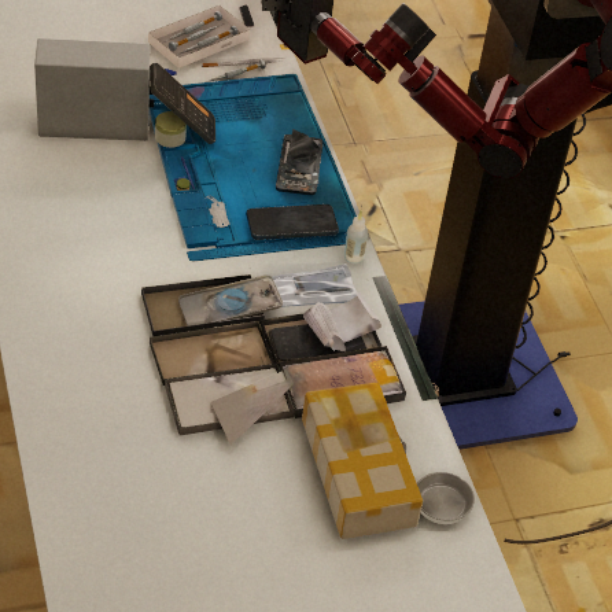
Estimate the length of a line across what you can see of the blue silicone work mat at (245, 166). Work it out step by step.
Actual span ≈ 30.2 cm
Edge pixels: (166, 175), (333, 157)
Span in pixels = √((333 − 166)² + (175 − 157)²) = 168 px
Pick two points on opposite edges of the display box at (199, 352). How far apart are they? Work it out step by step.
Actual span ≈ 17.7 cm
Edge pixels: (155, 361), (266, 340)
Span in pixels = √((266 − 155)² + (361 − 340)²) = 113 px
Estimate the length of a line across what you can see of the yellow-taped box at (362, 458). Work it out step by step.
Actual span ≈ 12.5 cm
Edge pixels: (319, 473), (401, 445)
Span in pixels = √((401 − 319)² + (473 − 445)²) = 87 px
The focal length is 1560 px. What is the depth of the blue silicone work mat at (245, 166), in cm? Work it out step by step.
Distance = focal length × actual span / span in pixels = 1560 × 30.2 / 168 = 280.4 cm
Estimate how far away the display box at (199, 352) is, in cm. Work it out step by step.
Distance = focal length × actual span / span in pixels = 1560 × 17.7 / 113 = 244.4 cm
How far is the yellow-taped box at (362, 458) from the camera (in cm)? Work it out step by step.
Distance = focal length × actual span / span in pixels = 1560 × 12.5 / 87 = 224.1 cm
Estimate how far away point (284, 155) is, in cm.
274.6
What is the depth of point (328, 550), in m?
2.187
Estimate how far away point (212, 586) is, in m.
2.121
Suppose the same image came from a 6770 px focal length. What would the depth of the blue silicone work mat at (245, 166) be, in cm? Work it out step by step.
Distance = focal length × actual span / span in pixels = 6770 × 30.2 / 168 = 1217.0 cm
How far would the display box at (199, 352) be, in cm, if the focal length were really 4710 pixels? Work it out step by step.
Distance = focal length × actual span / span in pixels = 4710 × 17.7 / 113 = 737.8 cm
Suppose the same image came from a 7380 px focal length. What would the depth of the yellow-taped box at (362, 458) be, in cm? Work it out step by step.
Distance = focal length × actual span / span in pixels = 7380 × 12.5 / 87 = 1060.3 cm
